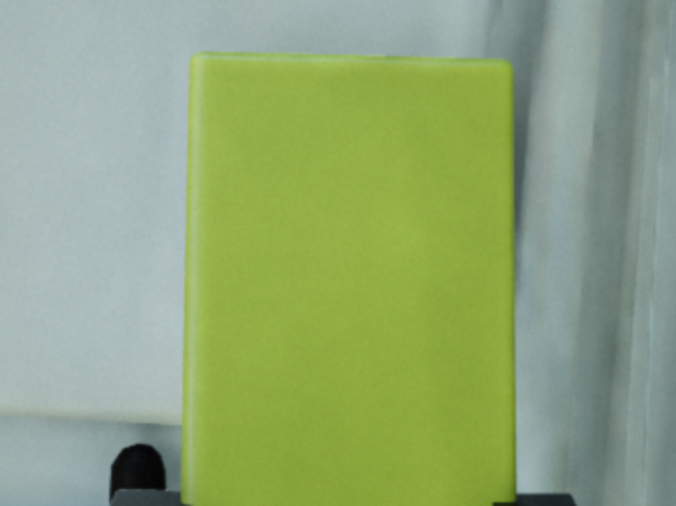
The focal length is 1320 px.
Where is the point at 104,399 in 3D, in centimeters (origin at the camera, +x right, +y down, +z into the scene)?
(-3.1, 1.9, 17.4)

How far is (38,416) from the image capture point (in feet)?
0.577

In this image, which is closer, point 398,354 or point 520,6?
point 398,354

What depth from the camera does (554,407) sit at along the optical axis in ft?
0.491

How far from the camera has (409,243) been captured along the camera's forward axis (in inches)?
4.53

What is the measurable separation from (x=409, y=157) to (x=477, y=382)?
0.067 feet

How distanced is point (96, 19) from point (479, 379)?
0.078m

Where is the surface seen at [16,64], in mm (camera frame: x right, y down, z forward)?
(-40, -24, 166)

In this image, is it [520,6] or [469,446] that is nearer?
[469,446]

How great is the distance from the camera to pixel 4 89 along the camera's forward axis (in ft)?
0.547

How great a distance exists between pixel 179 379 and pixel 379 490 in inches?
2.60

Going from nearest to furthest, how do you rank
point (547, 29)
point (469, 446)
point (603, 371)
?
point (469, 446), point (603, 371), point (547, 29)

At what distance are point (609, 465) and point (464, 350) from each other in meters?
0.036

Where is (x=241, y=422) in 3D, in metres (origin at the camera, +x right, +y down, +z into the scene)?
(-0.008, 0.014, 0.113)

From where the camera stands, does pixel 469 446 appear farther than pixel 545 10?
No

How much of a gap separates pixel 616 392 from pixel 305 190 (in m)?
0.045

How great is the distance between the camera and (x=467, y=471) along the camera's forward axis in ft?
0.371

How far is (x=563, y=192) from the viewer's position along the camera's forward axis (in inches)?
5.88

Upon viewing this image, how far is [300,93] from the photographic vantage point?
116 mm

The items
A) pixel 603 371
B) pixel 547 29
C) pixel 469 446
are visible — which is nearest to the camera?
pixel 469 446

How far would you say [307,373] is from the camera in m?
0.114

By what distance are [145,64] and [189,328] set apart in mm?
62

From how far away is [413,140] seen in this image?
116mm
